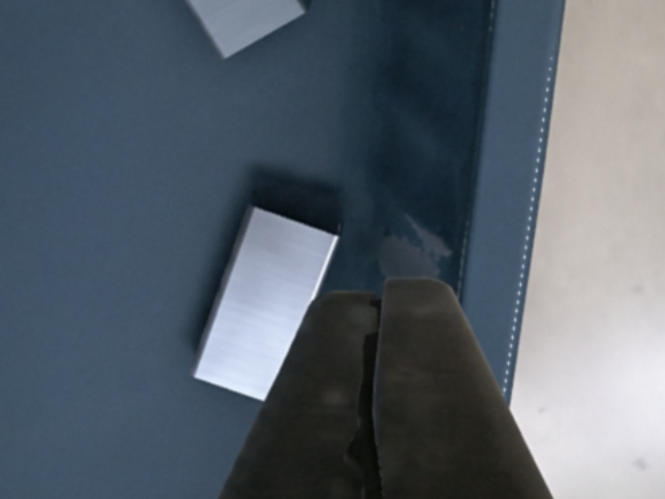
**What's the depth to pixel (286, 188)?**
roughly 22.4 centimeters

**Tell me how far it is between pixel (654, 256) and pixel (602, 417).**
roughly 2.6 centimeters

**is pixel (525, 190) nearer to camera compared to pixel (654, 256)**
yep

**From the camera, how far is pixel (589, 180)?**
roughly 22.5 centimeters

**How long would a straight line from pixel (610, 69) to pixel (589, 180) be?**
roughly 1.6 centimeters

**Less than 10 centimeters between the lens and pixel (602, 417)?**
nope

